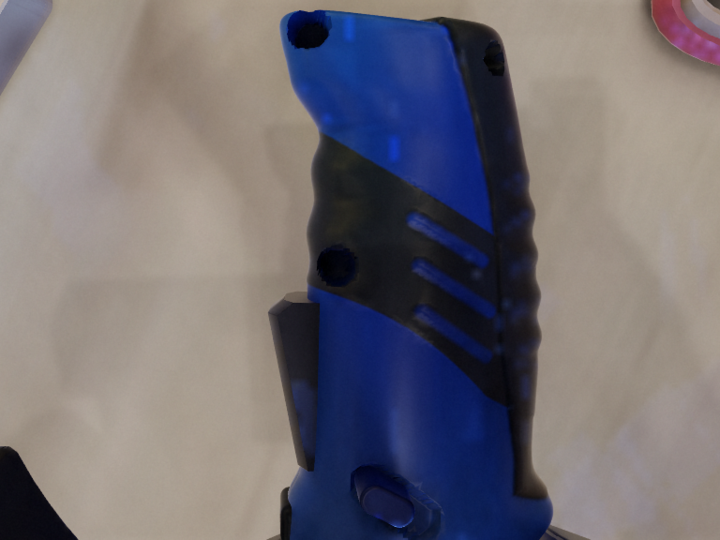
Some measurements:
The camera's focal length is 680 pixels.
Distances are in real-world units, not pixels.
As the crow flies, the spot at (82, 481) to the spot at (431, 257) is 0.162 meters.
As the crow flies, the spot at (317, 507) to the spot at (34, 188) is 0.145 meters.
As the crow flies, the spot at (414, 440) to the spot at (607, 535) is 0.124 meters.
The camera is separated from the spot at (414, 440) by 0.124 meters.
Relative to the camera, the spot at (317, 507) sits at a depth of 0.130 meters.
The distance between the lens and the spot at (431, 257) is 0.122 meters.
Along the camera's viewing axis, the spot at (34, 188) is 0.217 meters out.
